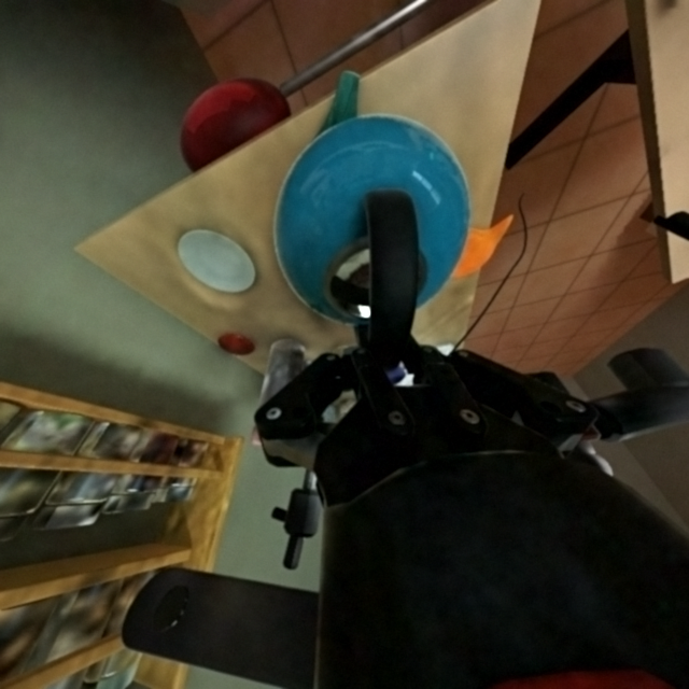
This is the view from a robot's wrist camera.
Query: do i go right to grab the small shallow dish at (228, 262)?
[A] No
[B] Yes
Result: [A]
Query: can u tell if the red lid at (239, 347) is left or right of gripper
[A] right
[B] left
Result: [B]
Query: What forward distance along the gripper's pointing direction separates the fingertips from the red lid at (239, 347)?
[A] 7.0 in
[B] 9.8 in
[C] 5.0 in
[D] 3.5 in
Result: [B]
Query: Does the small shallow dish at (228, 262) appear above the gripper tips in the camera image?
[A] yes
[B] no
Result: [A]
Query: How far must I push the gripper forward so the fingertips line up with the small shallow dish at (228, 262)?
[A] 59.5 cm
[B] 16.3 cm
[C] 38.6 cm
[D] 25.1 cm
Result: [B]
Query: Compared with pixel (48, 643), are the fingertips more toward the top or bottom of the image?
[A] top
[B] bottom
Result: [A]
